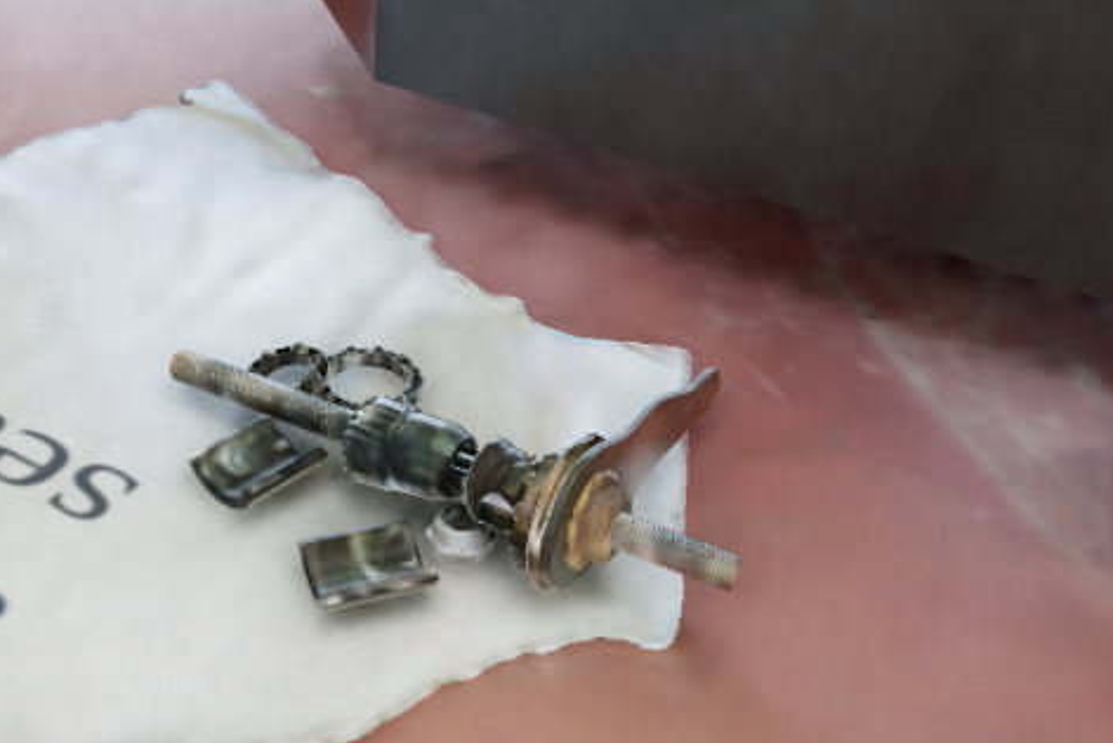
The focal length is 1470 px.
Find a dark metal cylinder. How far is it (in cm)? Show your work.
Pixel: (418, 444)
Opposite edges: (397, 490), (420, 410)
Size in pixels = √((420 - 397)² + (490 - 410)²) = 83 px
True size ≈ 2.2 cm
Distance from the camera = focal length × true size / size in pixels = 1470 × 2.2 / 83 = 39.0 cm
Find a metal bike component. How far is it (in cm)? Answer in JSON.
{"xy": [578, 517], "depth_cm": 35.6}
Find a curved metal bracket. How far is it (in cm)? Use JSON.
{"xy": [246, 477], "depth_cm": 38.9}
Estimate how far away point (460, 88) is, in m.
0.492
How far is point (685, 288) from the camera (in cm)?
49.2
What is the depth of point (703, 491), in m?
0.416
